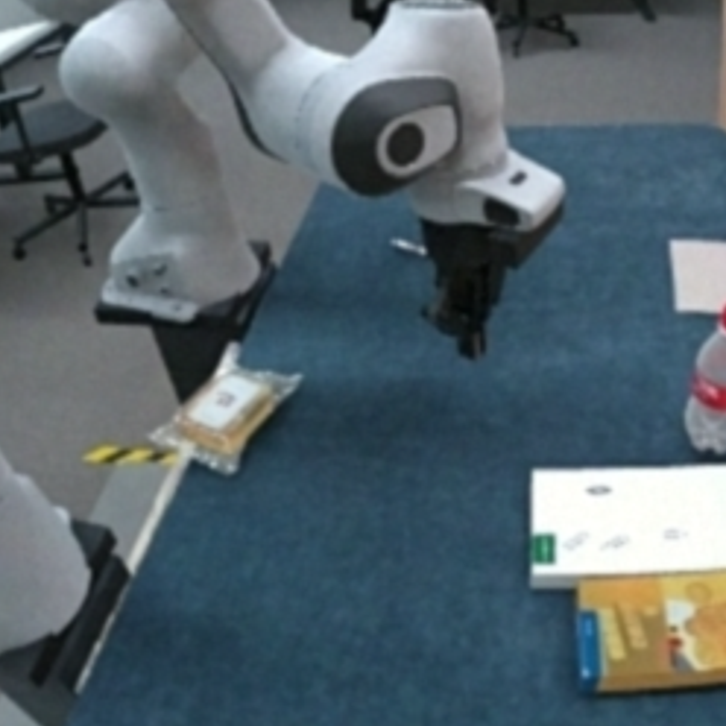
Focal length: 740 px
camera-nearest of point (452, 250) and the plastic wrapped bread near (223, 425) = point (452, 250)
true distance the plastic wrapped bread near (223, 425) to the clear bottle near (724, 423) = 19.1 in
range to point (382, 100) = 18.8 in
